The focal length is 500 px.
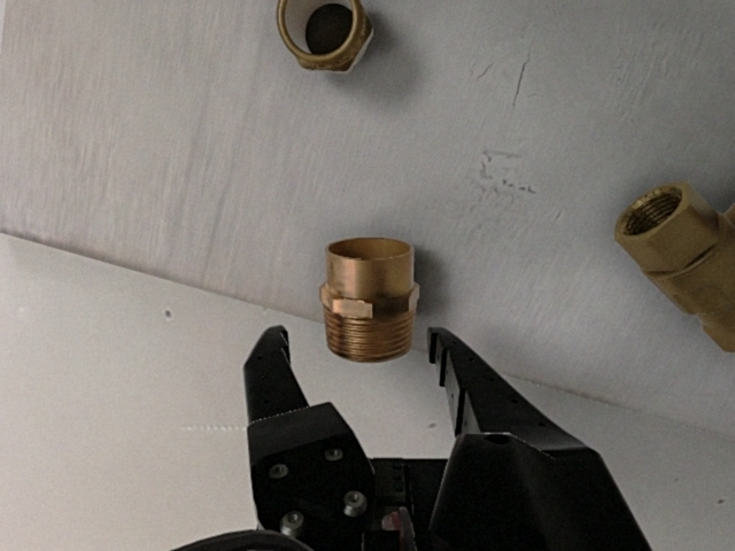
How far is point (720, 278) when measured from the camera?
15.5 centimetres

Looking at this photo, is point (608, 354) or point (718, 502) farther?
point (718, 502)

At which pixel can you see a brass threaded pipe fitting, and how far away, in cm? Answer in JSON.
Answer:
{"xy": [369, 276], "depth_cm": 16.0}

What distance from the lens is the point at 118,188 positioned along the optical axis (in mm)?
192

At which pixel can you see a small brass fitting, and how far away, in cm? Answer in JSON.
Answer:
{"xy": [288, 23], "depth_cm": 14.6}

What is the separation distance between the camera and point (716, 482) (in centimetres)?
22.5

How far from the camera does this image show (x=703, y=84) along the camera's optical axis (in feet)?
0.55

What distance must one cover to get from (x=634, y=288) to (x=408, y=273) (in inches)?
3.57

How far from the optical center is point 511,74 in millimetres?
170

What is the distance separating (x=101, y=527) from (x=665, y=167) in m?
0.30

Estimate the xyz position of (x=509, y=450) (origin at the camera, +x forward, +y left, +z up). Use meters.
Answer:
(0.088, -0.025, -0.031)

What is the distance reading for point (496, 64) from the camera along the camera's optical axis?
170 millimetres

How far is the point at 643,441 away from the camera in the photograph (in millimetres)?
221

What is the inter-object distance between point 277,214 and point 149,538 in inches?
7.44

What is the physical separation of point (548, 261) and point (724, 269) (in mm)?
54

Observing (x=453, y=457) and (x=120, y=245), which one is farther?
(x=120, y=245)

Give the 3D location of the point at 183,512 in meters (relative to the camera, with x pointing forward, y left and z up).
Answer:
(0.251, 0.092, -0.119)

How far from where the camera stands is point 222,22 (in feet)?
0.56

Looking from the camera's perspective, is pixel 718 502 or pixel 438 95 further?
pixel 718 502
